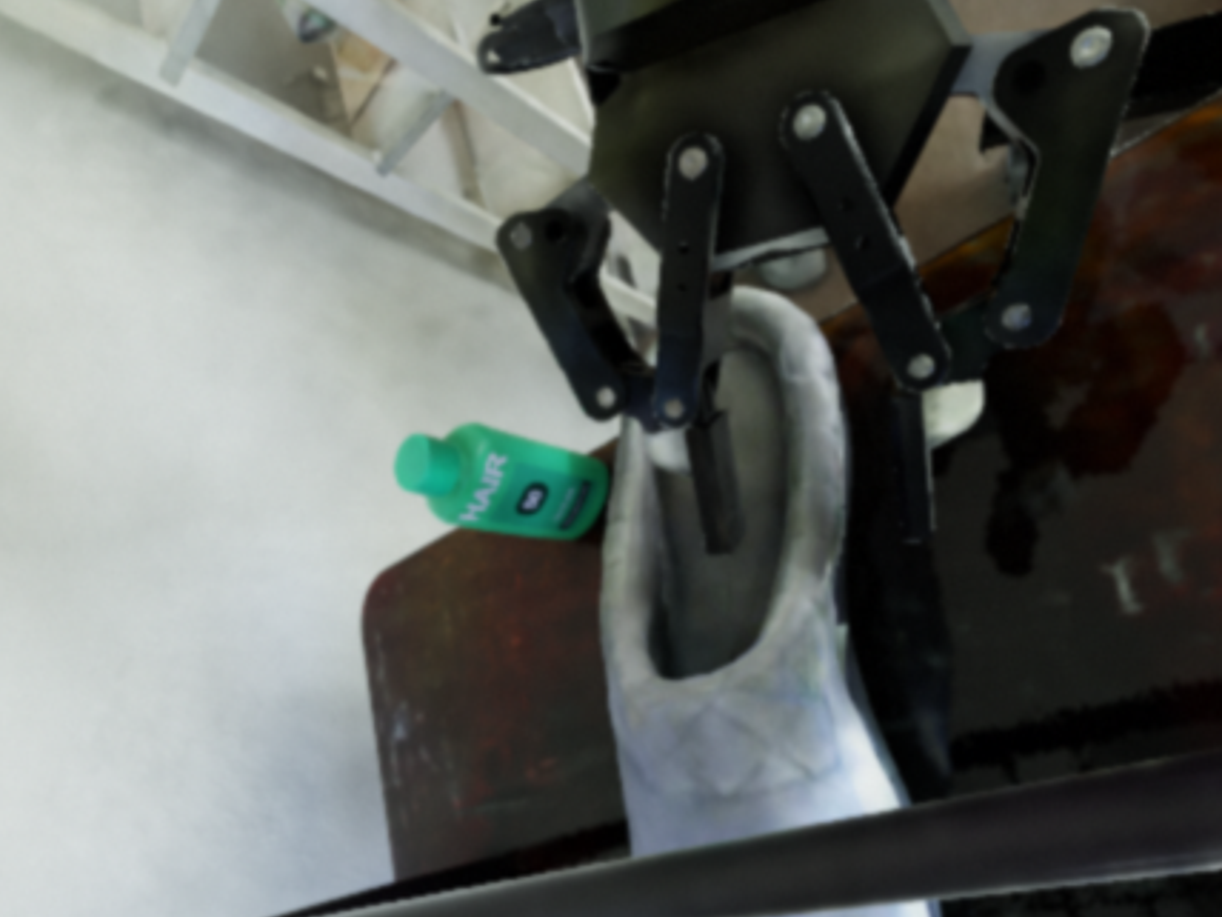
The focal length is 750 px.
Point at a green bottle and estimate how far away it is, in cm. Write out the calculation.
Pixel: (506, 504)
Edges: (505, 533), (532, 440)
Size in the image = √((532 − 505)² + (533 − 440)²) = 97 px
Physical size ≈ 3.9 cm
Distance from the camera = focal length × physical size / size in the image = 750 × 3.9 / 97 = 30.2 cm
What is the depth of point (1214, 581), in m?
0.195
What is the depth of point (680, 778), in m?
0.205
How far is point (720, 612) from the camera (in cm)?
26.1
